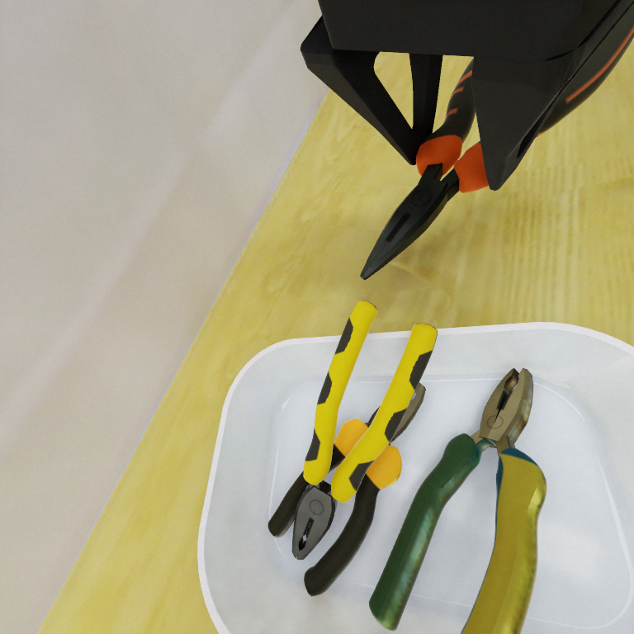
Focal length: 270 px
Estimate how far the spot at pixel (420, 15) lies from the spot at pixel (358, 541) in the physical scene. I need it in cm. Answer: Estimated: 23.5 cm.
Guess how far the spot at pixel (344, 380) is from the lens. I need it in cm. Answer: About 17.0 cm.
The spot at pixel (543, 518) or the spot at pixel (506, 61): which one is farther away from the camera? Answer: The spot at pixel (543, 518).
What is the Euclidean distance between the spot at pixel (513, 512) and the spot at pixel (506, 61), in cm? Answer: 17.0 cm
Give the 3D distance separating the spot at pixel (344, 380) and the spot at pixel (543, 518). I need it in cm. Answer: roughly 13.8 cm
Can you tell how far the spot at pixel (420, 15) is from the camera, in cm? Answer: The camera is 6.7 cm from the spot at pixel (420, 15).
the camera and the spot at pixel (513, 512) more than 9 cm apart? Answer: Yep
